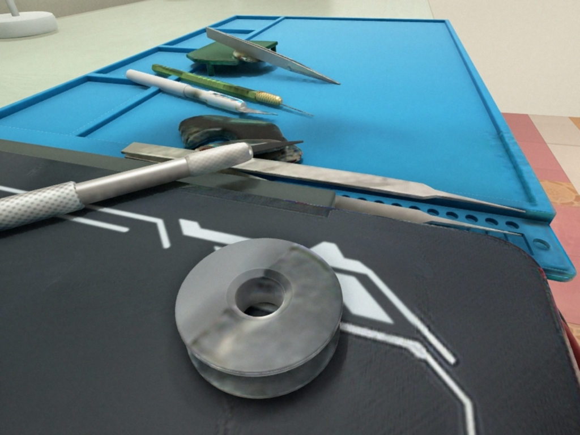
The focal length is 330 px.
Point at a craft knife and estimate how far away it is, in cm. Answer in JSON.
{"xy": [218, 98], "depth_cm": 19.7}
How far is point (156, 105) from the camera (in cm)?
21.0
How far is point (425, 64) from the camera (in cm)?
26.8
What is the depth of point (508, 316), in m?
0.065
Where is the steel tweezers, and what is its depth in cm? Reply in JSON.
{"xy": [409, 191], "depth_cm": 10.9}
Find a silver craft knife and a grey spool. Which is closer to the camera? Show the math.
Silver craft knife: at (82, 193), depth: about 9.2 cm
Grey spool: at (269, 265), depth: about 6.4 cm
Depths: 6.4 < 9.2
Closer to the camera: grey spool
